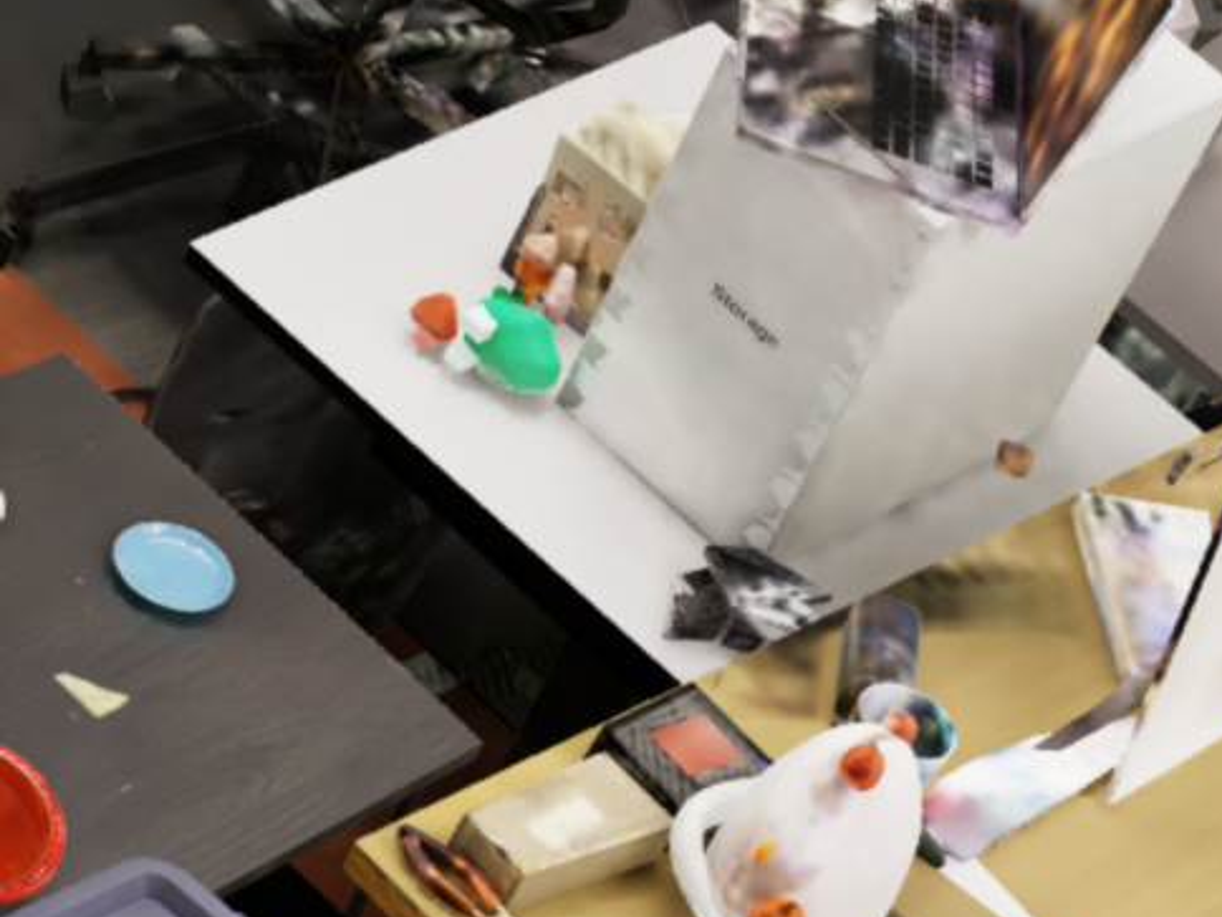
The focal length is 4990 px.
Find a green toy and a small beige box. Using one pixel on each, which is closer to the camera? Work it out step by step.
Green toy: pixel (536, 367), depth ≈ 442.2 cm
Small beige box: pixel (528, 832), depth ≈ 378.4 cm
Comparison: 378.4 < 442.2
Closer to the camera: small beige box
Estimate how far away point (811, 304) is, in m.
4.265
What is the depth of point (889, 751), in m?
3.764
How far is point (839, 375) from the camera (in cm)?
426.9
